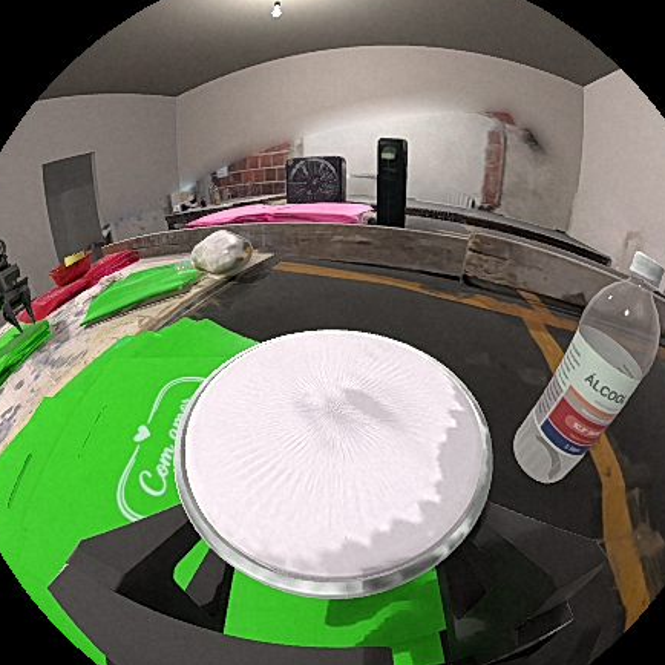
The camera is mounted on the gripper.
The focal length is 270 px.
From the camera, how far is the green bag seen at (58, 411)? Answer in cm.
23.4

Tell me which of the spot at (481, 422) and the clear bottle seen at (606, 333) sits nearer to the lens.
spot at (481, 422)

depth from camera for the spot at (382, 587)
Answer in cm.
3.0

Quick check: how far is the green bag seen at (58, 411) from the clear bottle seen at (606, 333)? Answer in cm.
60.7

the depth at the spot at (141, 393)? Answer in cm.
28.2

